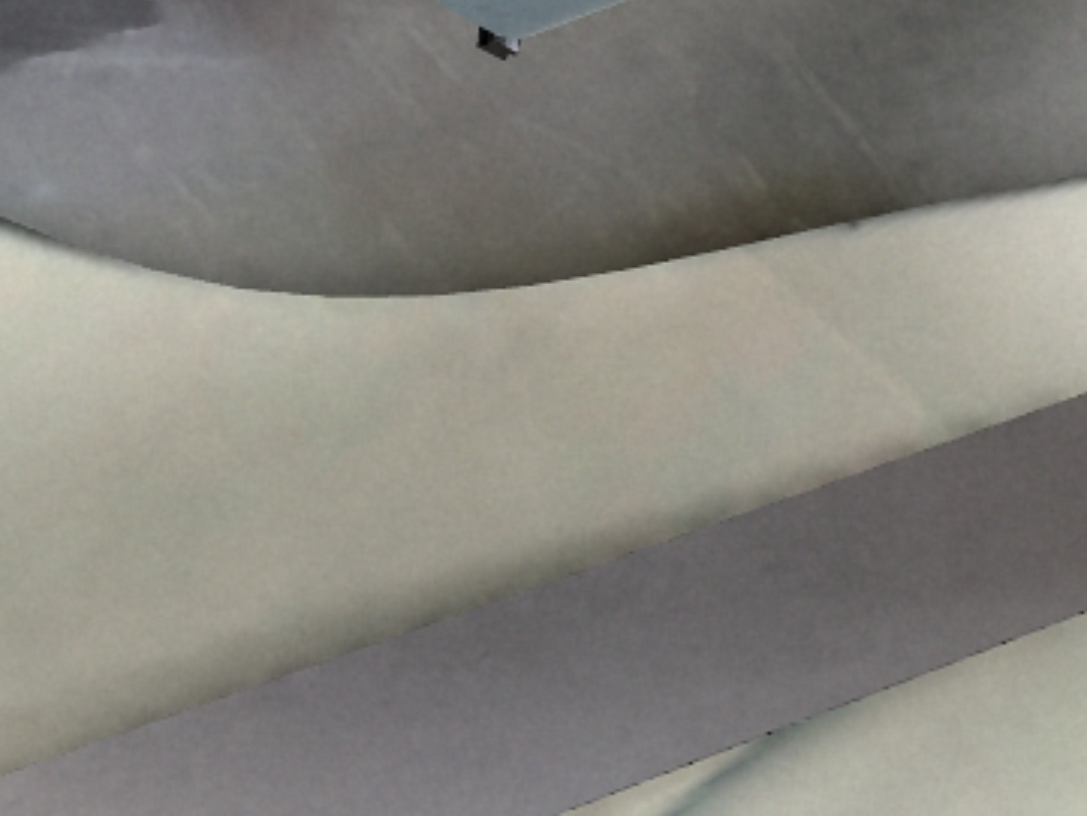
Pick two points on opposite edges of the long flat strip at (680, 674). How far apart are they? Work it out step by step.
Physical size ≈ 4.7 cm
Endpoints: (637, 551), (710, 757)
Size in pixels = √((710 - 637)² + (757 - 551)²) = 219 px
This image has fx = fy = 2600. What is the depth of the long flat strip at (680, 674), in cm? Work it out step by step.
Distance from the camera = focal length · physical size / size in pixels = 2600 · 4.7 / 219 = 55.8 cm
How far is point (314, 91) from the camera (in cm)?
60.7
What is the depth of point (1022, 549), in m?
0.583
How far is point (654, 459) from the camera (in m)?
0.580
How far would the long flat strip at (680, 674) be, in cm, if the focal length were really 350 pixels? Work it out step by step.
Distance from the camera = focal length · physical size / size in pixels = 350 · 4.7 / 219 = 7.5 cm
